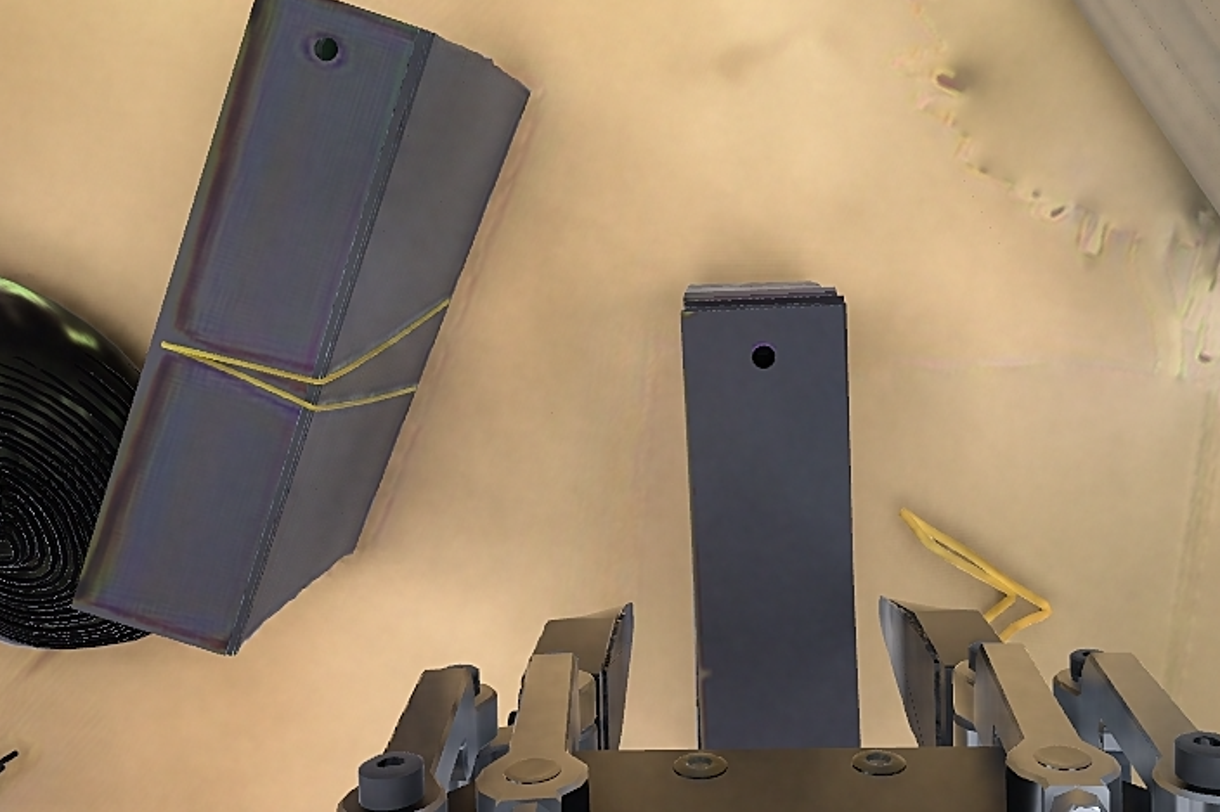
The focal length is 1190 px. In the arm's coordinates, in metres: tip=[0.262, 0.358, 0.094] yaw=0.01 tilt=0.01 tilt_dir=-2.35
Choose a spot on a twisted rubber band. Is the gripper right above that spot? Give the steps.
Twisted rubber band: pixel (990, 577)
Going straight down, the gripper lands at: (756, 608)
Error right in the image ≈ 0.063 m
Error up in the image ≈ -0.017 m (measured parallel to the ground, though from here the point appears above the landing spot)
Image right, in the arm's axes = (cos(yaw), sin(yaw)) = (cos(0.01), sin(0.01)) = (1.000, 0.010)
Image up, in the arm's axes = (-sin(yaw), cos(yaw)) = (-0.010, 1.000)
Move = error right * image right + error up * image up = 0.063 * (1.000, 0.010) + (-0.017) * (-0.010, 1.000) = (0.063, -0.016) m
Target = tip + move = (0.262, 0.358) + (0.063, -0.016) = (0.325, 0.342) m
Length of the move = sqrt(0.063^2 + (-0.016)^2) = 0.065 m
Lined up (within 0.02 m)? 0.065 >= 0.02, so no
